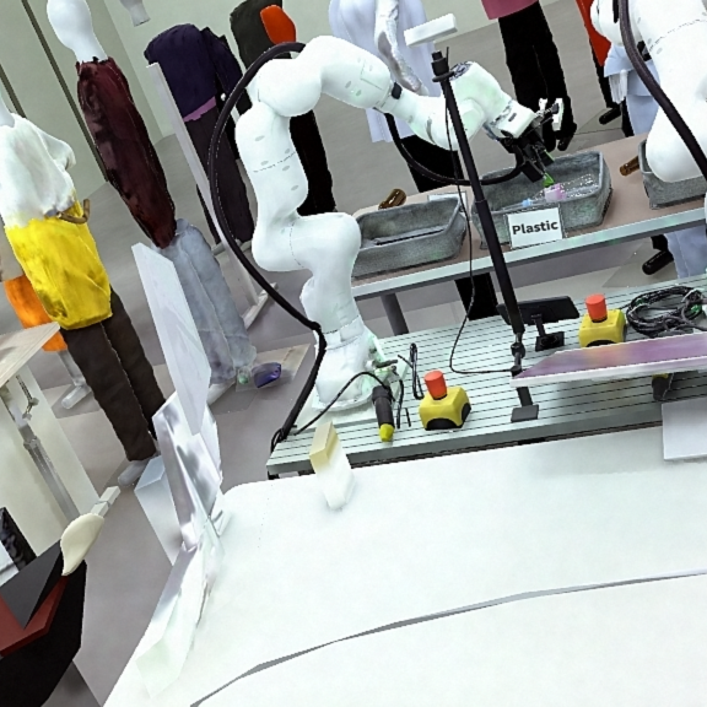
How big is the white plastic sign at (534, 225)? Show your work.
True size ≈ 12.1 cm
Edge pixels: (506, 232), (562, 220)
Apparent size = √((562 - 506)² + (232 - 220)²) = 57 px
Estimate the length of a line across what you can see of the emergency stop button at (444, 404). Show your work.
True size ≈ 9.5 cm
Edge pixels: (444, 380), (444, 429)
Apparent size = 429 - 380 = 49 px
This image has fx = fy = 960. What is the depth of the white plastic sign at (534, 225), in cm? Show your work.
Distance = focal length · true size / apparent size = 960 · 12.1 / 57 = 203.8 cm
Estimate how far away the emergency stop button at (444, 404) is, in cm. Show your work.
Distance = focal length · true size / apparent size = 960 · 9.5 / 49 = 186.1 cm
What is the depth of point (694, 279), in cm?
200.7
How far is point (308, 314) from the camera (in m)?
2.087
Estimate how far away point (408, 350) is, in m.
2.235
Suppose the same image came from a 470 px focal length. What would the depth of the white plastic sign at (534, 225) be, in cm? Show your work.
Distance = focal length · true size / apparent size = 470 · 12.1 / 57 = 99.8 cm
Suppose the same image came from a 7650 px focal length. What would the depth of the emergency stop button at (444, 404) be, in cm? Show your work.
Distance = focal length · true size / apparent size = 7650 · 9.5 / 49 = 1483.2 cm
